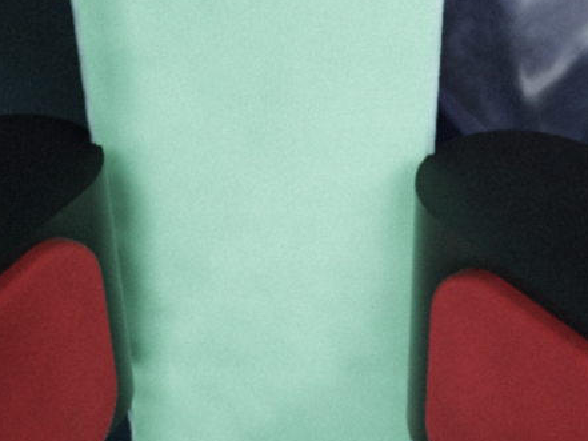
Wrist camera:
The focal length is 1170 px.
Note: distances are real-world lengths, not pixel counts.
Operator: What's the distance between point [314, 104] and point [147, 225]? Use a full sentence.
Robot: The segment joining point [314, 104] and point [147, 225] has a length of 0.03 m.
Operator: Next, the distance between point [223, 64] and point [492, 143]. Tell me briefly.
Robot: Straight-line distance, point [223, 64] to point [492, 143]: 0.03 m.
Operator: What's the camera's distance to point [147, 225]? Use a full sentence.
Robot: Point [147, 225] is at a depth of 0.15 m.
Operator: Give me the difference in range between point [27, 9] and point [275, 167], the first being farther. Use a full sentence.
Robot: How much farther point [27, 9] is than point [275, 167] from the camera: 0.15 m.
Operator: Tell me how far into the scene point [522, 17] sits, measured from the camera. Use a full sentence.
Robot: The range from the camera to point [522, 17] is 0.25 m.
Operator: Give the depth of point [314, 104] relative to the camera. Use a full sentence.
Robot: The z-distance from the camera to point [314, 104] is 0.14 m.
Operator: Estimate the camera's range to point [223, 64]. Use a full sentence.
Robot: Relative to the camera, point [223, 64] sits at a depth of 0.14 m.
